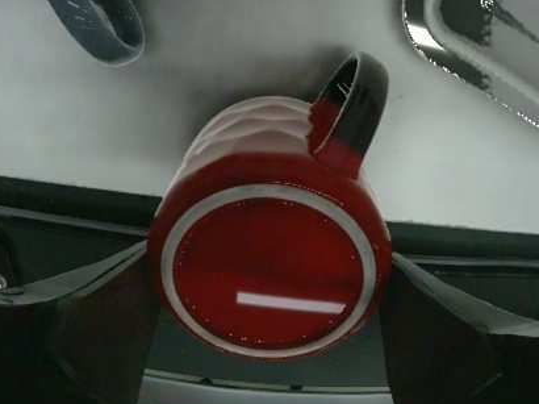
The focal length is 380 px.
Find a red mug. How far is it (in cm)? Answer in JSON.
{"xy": [249, 262], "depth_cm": 11.8}
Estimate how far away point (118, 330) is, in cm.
9.6
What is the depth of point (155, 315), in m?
0.130
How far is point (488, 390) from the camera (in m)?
0.066
